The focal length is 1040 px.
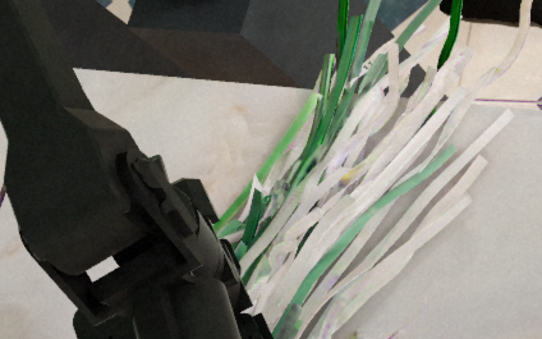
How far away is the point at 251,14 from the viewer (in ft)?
3.261

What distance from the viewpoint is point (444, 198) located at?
81.2 centimetres

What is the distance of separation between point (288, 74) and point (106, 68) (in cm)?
47.6

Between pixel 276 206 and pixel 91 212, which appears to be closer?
pixel 91 212

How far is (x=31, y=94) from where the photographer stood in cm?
58.2

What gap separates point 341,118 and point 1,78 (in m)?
0.356

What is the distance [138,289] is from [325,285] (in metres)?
0.272

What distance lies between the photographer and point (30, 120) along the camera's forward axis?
0.580 metres

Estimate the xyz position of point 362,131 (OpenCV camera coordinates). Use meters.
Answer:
(0.076, -0.032, 0.863)

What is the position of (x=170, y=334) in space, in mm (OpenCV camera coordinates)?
(-54, 89, 573)

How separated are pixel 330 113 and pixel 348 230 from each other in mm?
112

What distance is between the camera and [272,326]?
82.8 cm

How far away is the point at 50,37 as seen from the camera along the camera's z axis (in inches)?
23.86

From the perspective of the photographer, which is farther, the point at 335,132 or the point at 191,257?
the point at 335,132

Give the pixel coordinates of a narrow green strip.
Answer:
(329, 64)

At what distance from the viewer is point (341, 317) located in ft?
2.677

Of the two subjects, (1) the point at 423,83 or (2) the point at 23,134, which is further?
(1) the point at 423,83

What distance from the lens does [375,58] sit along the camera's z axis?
899mm
